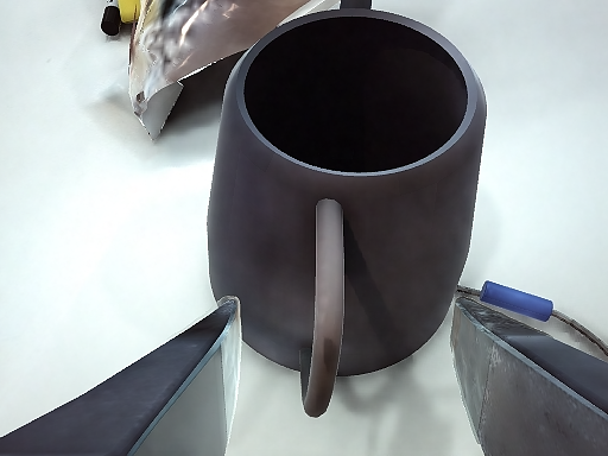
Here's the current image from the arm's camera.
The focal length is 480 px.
### from the fingertips, is the point at (605, 177) under 200 millimetres away
Reply YES or NO.
NO.

### Figure out whether the point at (99, 232) lies left or right of the hand.
Left.

### How far should you strafe to line up with the point at (92, 182)? Report lengths in mm. Say it as you would aloud.
One hundred seventy-five millimetres left.

### How much do the fingers need to go left or right to get in line with the dark container at (310, 247)? Report lengths in mm. Say it as you would aloud.
Six millimetres left.

